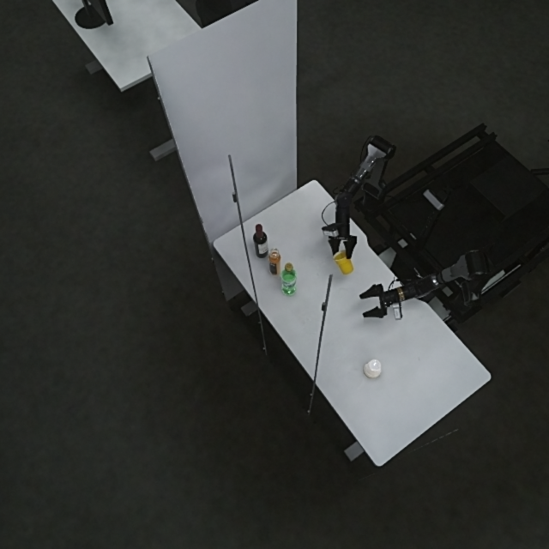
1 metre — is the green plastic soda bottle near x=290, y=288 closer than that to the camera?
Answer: No
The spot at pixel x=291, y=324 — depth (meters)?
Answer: It's 2.18 metres away.
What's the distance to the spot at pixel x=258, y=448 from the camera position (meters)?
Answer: It's 2.69 metres away.
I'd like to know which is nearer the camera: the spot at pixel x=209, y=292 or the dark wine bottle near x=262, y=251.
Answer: The dark wine bottle near x=262, y=251 is closer.
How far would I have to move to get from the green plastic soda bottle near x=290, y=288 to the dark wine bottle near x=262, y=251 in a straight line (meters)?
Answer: 0.22 metres
